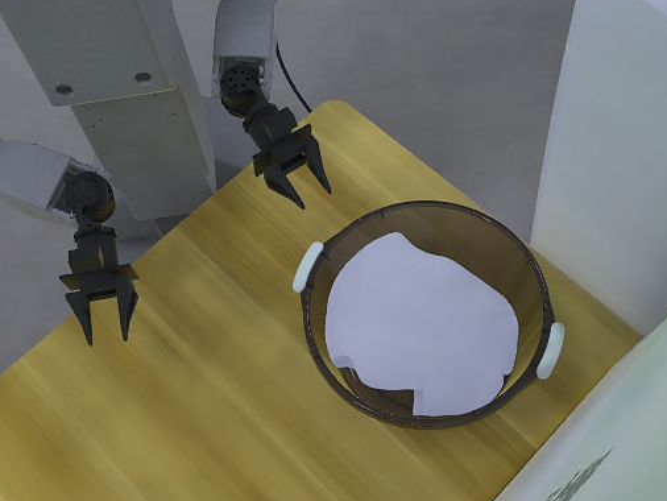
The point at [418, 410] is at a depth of 1.48 m.
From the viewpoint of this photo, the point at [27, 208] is 1.43 m away.
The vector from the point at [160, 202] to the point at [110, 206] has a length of 0.41 m.
